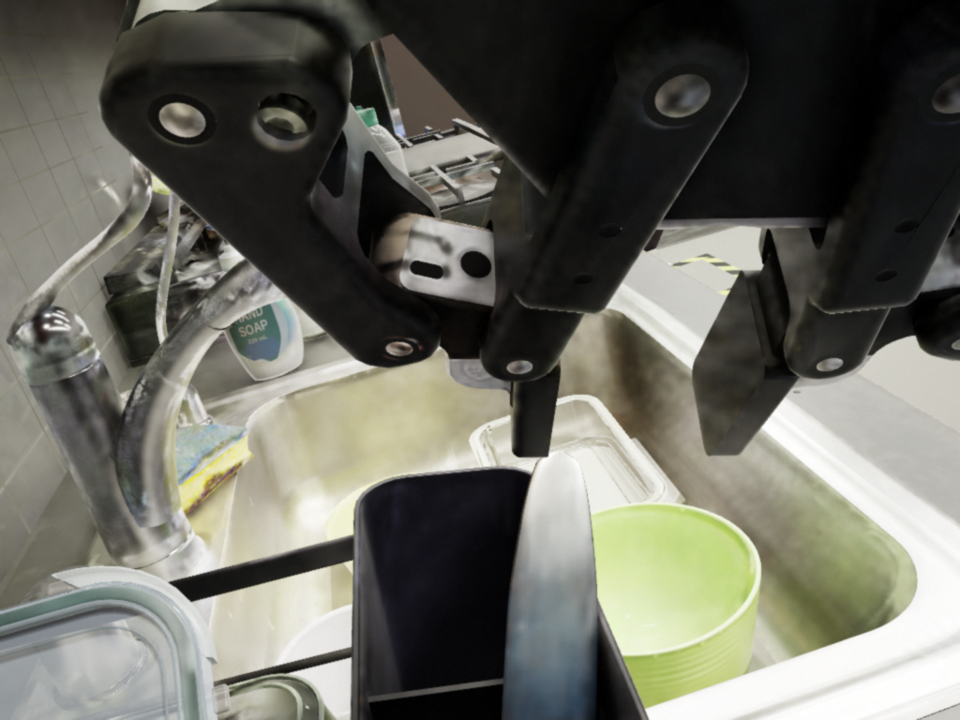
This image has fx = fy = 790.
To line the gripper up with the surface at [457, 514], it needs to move 36mm left.
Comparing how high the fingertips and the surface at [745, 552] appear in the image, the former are higher.
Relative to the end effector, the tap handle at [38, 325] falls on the left.
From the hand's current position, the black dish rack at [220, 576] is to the left.
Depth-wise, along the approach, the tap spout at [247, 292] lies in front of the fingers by 178mm.
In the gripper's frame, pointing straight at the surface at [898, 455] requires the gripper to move up.
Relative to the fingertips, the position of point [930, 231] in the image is higher.
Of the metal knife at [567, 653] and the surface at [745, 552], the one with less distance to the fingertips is the metal knife at [567, 653].
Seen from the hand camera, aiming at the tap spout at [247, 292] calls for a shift up.
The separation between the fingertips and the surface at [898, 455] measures 359mm.
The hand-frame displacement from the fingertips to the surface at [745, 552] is 135mm right, 66mm up and 327mm forward.
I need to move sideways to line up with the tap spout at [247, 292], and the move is 147mm left.
